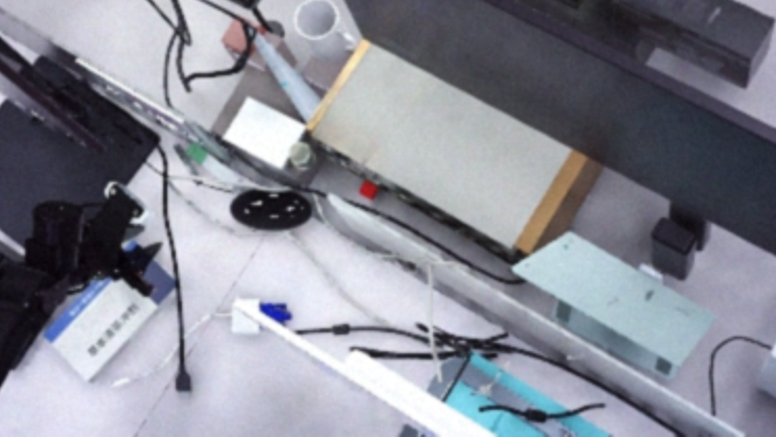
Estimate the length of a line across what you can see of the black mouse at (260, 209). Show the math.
Actual size ≈ 11.6 cm
Endpoints: (230, 208), (313, 213)
Size in the image = sqrt((313 - 230)^2 + (213 - 208)^2) = 83 px
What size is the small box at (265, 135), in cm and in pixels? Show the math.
Actual size ≈ 7.1 cm
Endpoints: (254, 156), (278, 111)
Size in the image = sqrt((278 - 254)^2 + (156 - 111)^2) = 51 px
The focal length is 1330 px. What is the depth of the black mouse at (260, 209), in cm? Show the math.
Distance = focal length * actual size / size in the image = 1330 * 11.6 / 83 = 185.9 cm
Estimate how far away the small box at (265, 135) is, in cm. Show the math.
Distance = focal length * actual size / size in the image = 1330 * 7.1 / 51 = 185.2 cm
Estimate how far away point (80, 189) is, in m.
1.931
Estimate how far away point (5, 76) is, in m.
1.394
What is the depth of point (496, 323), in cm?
174.9
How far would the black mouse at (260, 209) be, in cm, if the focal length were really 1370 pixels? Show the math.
Distance = focal length * actual size / size in the image = 1370 * 11.6 / 83 = 191.5 cm
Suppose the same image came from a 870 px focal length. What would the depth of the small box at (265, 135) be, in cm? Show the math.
Distance = focal length * actual size / size in the image = 870 * 7.1 / 51 = 121.1 cm
